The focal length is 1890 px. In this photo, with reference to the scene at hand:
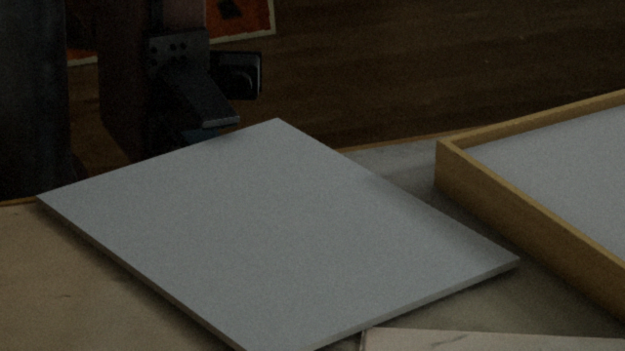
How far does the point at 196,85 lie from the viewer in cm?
110.2

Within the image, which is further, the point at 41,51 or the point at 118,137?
the point at 118,137

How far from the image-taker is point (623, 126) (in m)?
1.059

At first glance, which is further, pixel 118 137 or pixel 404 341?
pixel 118 137

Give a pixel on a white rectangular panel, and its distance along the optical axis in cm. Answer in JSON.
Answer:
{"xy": [285, 271], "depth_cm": 94.3}

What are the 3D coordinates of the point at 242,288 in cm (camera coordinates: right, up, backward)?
(-3.4, -5.5, -92.8)

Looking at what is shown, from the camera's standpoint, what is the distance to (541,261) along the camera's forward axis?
3.169 feet

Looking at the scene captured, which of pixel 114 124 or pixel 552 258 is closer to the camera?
pixel 552 258

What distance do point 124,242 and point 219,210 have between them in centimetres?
5.9

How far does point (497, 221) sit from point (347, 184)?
8.8 centimetres

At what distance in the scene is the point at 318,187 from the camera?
1.023 m

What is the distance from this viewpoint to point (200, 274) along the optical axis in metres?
0.939

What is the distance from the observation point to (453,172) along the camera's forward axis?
101.7cm

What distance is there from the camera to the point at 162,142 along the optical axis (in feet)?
3.763

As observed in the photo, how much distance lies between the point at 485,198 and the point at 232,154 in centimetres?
15.1

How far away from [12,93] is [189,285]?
0.205 m

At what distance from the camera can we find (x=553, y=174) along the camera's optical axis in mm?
1007

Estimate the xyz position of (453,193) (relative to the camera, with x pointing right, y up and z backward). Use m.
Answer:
(0.076, -0.010, -1.023)
